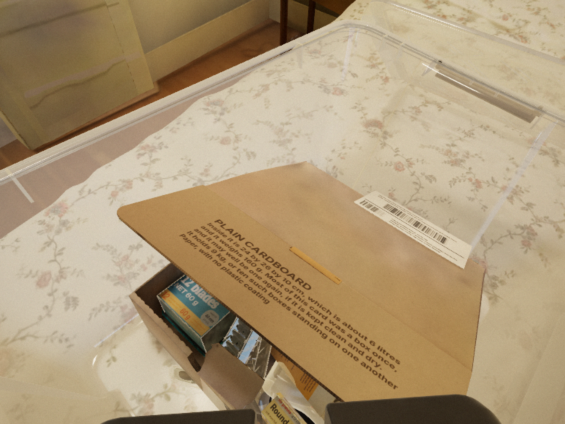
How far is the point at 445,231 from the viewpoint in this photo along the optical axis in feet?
1.645

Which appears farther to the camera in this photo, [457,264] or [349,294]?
[457,264]

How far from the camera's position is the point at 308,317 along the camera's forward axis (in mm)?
241

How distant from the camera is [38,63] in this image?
1.532 meters

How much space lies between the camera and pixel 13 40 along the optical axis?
142.0 centimetres

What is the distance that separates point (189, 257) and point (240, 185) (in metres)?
0.141

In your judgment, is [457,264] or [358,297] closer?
[358,297]

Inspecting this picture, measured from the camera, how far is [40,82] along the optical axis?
1.580 meters

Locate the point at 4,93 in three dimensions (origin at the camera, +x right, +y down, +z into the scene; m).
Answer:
(-1.170, -0.499, 1.495)

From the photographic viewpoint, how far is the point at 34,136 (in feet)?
5.529

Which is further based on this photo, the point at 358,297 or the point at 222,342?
the point at 222,342

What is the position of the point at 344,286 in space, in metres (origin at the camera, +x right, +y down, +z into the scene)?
(0.050, 0.060, 0.286)

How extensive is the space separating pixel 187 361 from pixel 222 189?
0.181m

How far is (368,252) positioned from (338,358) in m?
0.156

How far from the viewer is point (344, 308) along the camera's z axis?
262 millimetres

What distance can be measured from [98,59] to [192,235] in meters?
1.820

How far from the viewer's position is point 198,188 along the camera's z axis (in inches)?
13.25

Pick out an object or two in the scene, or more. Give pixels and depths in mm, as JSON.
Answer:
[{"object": "brown cardboard box", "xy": [342, 316], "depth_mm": 254}]
